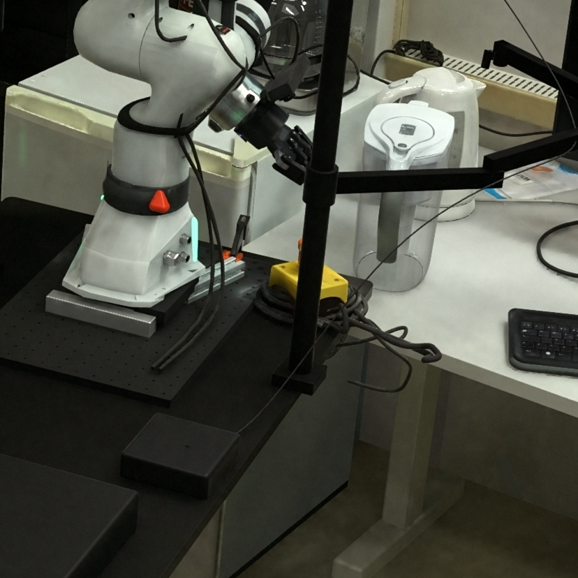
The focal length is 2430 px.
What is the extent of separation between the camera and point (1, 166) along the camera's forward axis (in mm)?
4901

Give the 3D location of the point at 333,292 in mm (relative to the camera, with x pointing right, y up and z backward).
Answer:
(64, -5, -3487)

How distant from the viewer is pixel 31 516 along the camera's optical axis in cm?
288.0

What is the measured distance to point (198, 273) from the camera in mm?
3500

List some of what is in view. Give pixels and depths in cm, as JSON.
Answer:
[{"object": "black keyboard", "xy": [563, 339], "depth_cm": 371.1}, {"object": "black cable", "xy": [546, 265], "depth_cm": 398.2}]

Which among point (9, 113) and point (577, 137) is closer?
point (577, 137)

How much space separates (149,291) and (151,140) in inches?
8.41

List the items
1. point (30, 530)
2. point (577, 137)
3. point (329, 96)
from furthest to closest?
point (577, 137) > point (329, 96) > point (30, 530)

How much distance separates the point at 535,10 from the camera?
14.096 feet

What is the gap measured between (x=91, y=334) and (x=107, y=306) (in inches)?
1.95

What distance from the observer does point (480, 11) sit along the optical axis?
4.355 m

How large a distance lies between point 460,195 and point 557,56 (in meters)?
0.376

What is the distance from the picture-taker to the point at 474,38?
4.381 meters

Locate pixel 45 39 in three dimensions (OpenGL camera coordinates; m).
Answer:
(-0.469, 0.480, -4.678)

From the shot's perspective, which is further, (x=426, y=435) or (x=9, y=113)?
(x=426, y=435)

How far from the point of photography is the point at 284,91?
3.602 metres

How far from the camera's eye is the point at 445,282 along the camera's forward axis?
3.902 meters

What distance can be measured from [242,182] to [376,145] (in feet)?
0.928
